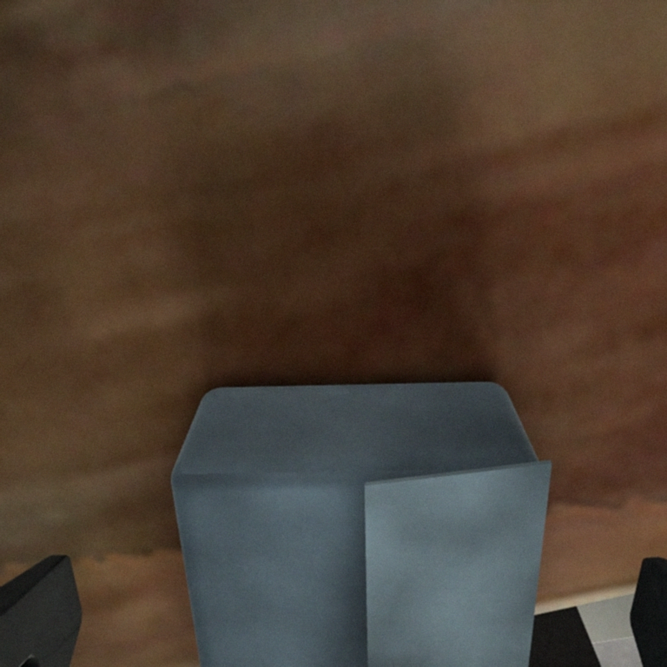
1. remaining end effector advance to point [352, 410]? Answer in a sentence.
The gripper's remaining advance to be level with point [352, 410] is 0.7cm.
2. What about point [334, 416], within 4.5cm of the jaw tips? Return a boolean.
true
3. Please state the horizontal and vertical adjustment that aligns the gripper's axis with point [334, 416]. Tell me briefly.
It's 0.3cm left and 2.9cm up in the gripper's frame.
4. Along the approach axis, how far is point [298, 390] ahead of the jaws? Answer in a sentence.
Along where the gripper points, the separation between its tips and point [298, 390] is 1.4cm.
